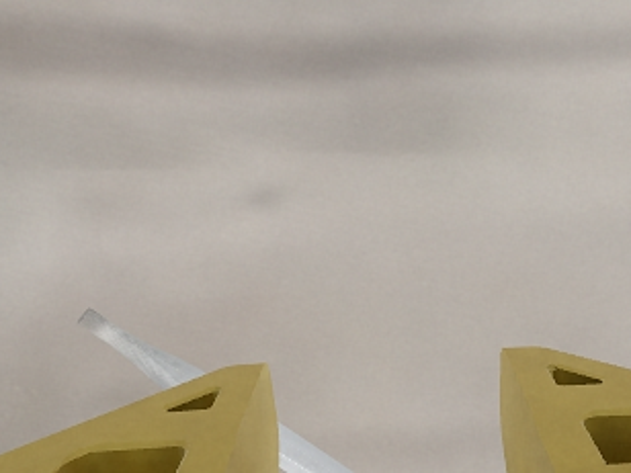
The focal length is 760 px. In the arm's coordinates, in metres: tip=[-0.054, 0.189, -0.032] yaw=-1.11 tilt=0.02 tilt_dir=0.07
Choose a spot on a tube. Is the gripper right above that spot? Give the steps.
Tube: pixel (138, 351)
Spot straight below the gripper: (377, 207)
Gap right in the image ≈ -0.044 m
Gap up in the image ≈ -0.024 m
Image right, in the arm's axes = (cos(yaw), sin(yaw)) = (cos(-1.11), sin(-1.11)) = (0.445, -0.896)
Image up, in the arm's axes = (-sin(yaw), cos(yaw)) = (0.896, 0.445)
Move = gap right · image right + gap up · image up = -0.044 · (0.445, -0.896) + (-0.024) · (0.896, 0.445) = (-0.041, 0.029) m
Target = tip + move = (-0.054, 0.189) + (-0.041, 0.029) = (-0.095, 0.218) m
Length of the move = √((-0.041)² + 0.029²) = 0.050 m
Lined up (within 0.02 m)? 0.050 ≥ 0.02, so no
